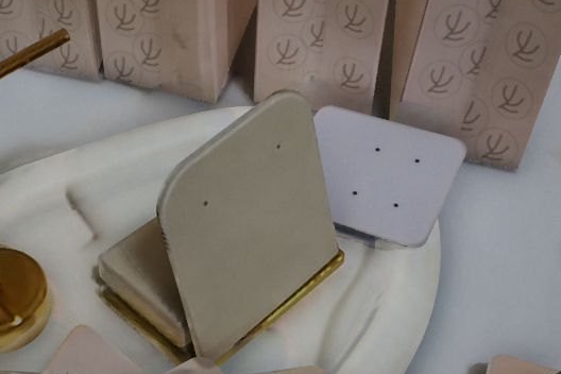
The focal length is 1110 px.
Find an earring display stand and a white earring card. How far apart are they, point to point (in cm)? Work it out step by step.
Earring display stand: at (234, 247), depth ≈ 32.4 cm
White earring card: at (371, 188), depth ≈ 37.7 cm
Gap across the image ≈ 5.0 cm
Depth gap = 37.7 - 32.4 = 5.3 cm
Total distance = √(gap across the image² + depth gap²) = √(5.0² + 5.3²) = 7.3 cm
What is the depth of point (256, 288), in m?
0.338
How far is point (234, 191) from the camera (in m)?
0.315
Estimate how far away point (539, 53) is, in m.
0.361
